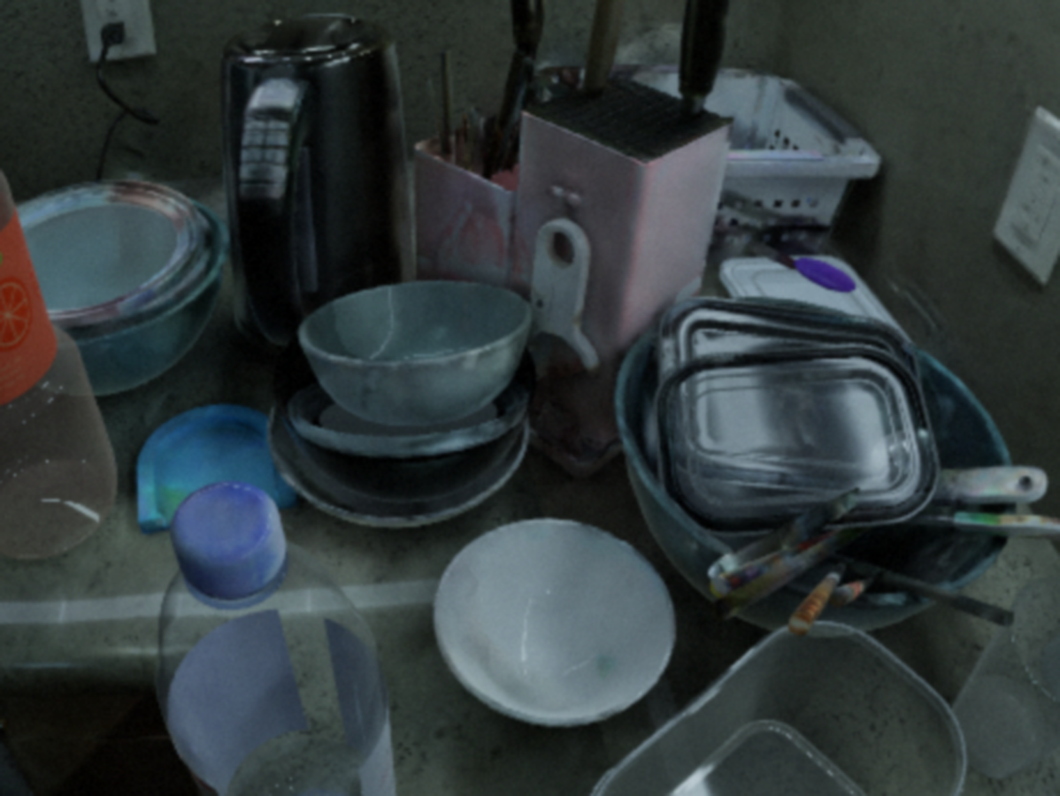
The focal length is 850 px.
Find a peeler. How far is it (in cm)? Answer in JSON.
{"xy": [552, 314], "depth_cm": 53.9}
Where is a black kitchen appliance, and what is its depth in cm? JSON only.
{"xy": [355, 233], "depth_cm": 61.1}
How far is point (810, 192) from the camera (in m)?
0.73
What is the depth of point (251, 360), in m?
0.68
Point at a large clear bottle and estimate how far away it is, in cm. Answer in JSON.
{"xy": [33, 488], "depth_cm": 47.5}
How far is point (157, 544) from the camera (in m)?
0.54
